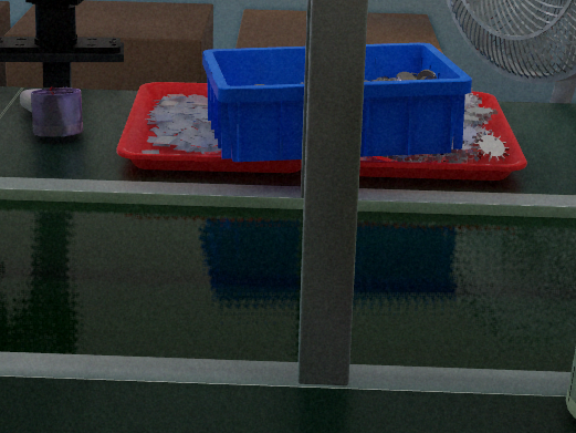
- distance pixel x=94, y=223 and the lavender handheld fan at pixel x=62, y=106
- 0.26 m
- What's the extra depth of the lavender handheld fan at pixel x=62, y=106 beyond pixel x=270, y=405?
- 0.61 m
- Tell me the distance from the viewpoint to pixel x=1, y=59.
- 2.02 m
